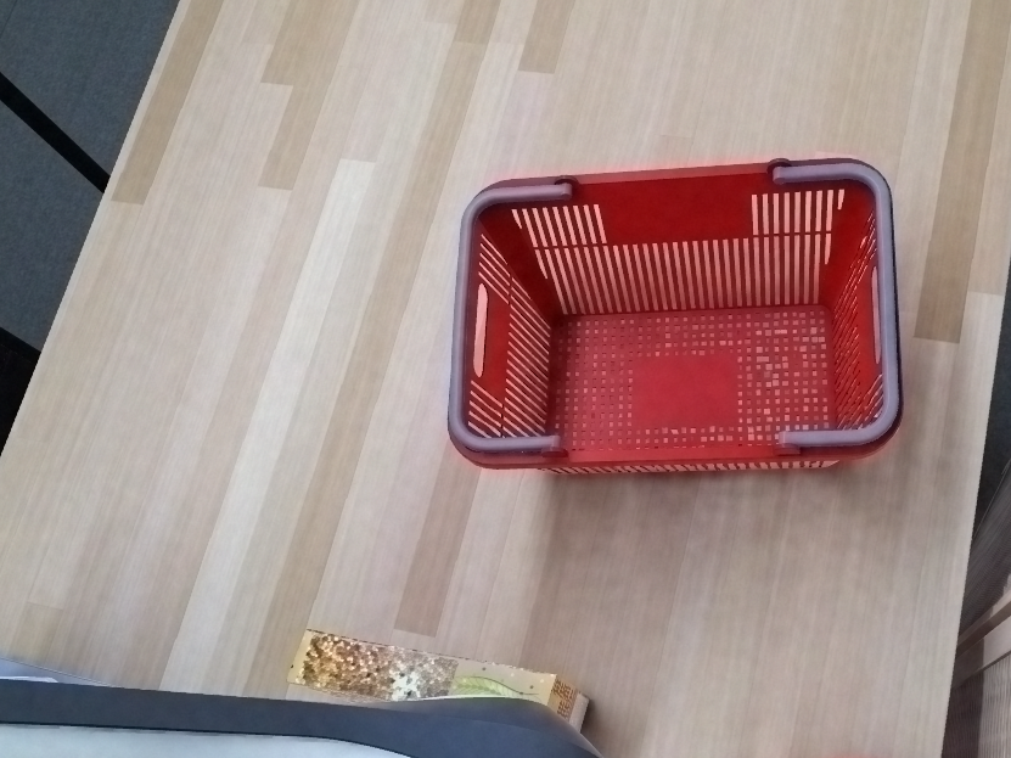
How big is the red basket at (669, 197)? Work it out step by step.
Physical size ≈ 27.7 cm
Edge pixels: (452, 321), (898, 310)
Size in the image = √((898 - 452)² + (321 - 310)²) = 446 px
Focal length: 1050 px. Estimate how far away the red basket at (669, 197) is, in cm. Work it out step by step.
Distance = focal length · physical size / size in the image = 1050 · 27.7 / 446 = 65.2 cm
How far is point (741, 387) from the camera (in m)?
0.78
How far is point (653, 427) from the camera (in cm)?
78.4
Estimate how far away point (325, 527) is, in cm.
80.0
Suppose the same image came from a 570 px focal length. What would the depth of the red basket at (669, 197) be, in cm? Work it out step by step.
Distance = focal length · physical size / size in the image = 570 · 27.7 / 446 = 35.4 cm
